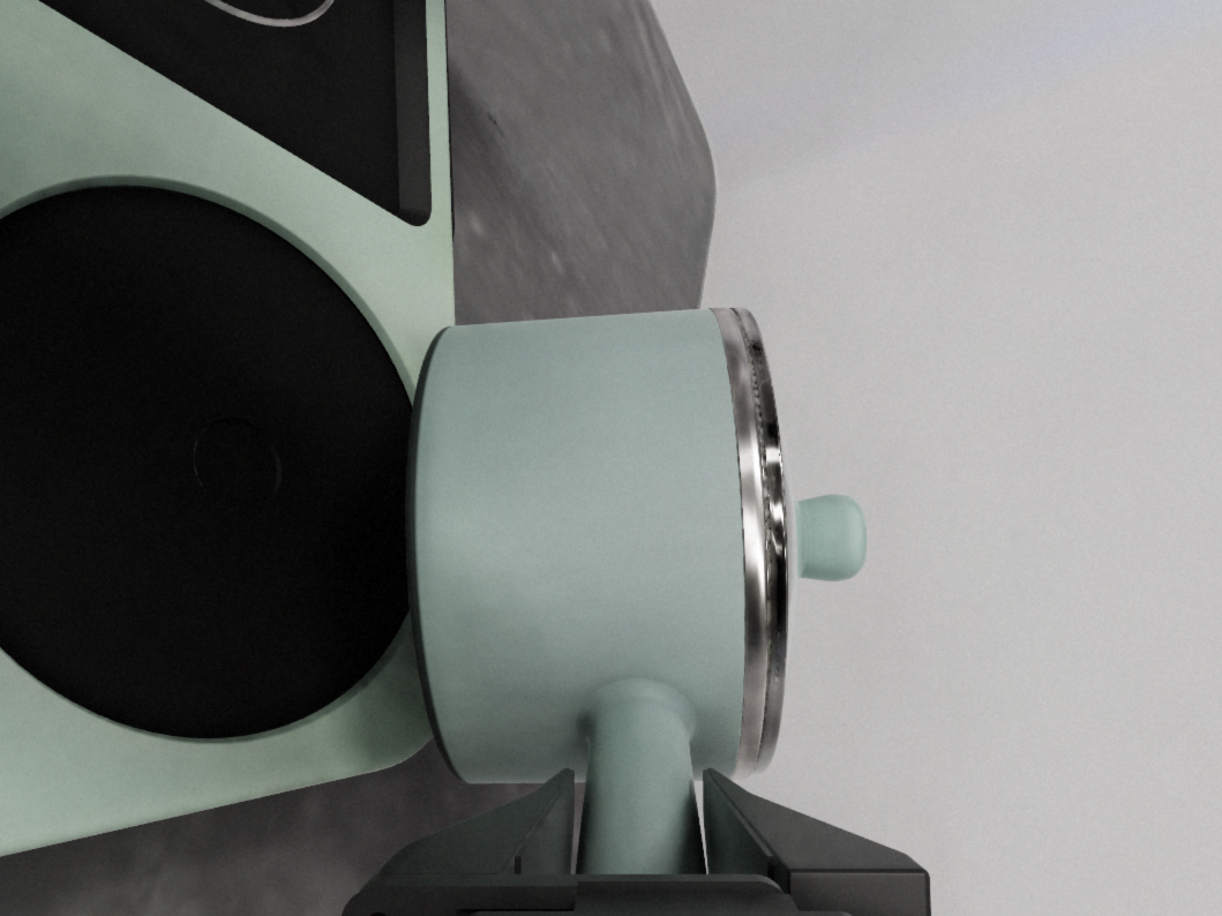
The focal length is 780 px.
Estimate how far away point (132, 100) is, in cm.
20.6
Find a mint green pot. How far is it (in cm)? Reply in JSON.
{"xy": [524, 457], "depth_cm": 19.9}
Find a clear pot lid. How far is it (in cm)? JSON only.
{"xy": [815, 524], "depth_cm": 26.0}
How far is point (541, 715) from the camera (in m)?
0.209
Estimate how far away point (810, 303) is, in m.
0.667
